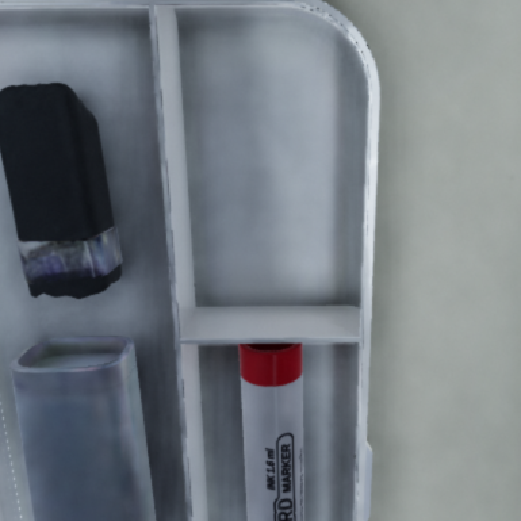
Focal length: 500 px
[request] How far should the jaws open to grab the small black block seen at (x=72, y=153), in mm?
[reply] Around 18 millimeters, I'd say.
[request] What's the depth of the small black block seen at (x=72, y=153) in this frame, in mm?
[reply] It's roughly 91 millimeters from the lens.
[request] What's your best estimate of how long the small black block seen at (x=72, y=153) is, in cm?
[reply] Somewhere around 4.0 centimeters.
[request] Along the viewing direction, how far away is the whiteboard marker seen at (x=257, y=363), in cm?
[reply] Its depth is about 10.5 centimeters.
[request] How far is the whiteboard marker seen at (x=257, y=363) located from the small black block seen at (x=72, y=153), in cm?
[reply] Roughly 5.4 centimeters in a straight line.
